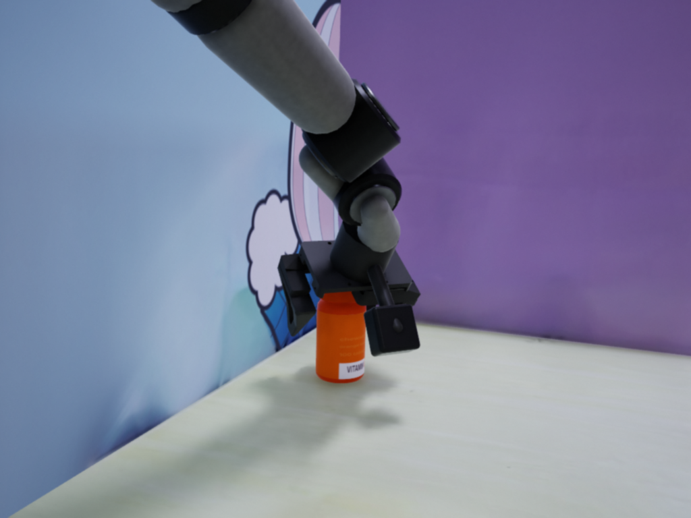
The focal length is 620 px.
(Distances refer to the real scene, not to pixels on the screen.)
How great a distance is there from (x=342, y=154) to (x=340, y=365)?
0.265 m

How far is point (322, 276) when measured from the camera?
581 millimetres

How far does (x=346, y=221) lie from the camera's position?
527 mm

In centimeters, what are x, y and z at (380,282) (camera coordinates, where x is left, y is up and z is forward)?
(-3.3, -2.2, 56.6)

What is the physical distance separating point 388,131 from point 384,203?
0.069 m

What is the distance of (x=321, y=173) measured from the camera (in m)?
0.491

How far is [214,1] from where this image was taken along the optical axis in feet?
1.130

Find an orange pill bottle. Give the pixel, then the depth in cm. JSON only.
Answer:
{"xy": [333, 334], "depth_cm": 64.4}

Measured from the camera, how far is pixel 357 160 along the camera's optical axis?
0.470 m

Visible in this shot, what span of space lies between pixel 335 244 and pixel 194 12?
0.924 feet

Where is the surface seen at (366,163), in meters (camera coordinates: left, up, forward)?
(-0.016, 0.074, 0.477)

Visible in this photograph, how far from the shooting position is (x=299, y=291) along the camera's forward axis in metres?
0.591

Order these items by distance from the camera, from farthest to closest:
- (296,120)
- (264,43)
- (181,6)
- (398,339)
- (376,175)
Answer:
(398,339), (376,175), (296,120), (264,43), (181,6)

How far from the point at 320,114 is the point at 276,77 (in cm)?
4.7

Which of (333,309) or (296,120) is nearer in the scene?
(296,120)

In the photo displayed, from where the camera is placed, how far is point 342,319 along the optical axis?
640 millimetres

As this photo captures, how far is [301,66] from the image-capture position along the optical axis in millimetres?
399

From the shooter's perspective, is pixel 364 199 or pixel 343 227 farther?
pixel 343 227
